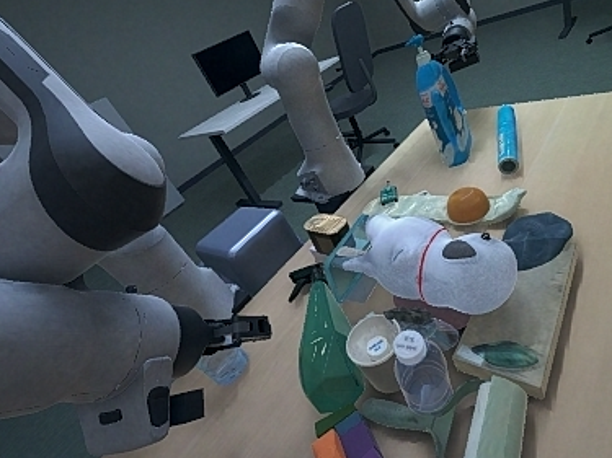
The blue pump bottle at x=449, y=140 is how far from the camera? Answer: 81.6 centimeters
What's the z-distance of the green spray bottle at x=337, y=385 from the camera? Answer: 46.8 centimeters
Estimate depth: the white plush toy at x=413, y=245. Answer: 46.7 centimeters
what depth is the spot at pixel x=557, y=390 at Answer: 37.2 centimeters
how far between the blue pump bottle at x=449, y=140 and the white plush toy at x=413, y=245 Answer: 46.9 centimeters
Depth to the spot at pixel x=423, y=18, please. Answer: 102.8 centimeters
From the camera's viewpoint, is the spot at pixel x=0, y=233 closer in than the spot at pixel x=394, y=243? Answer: yes
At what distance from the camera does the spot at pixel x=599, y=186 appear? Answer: 56.0 centimeters
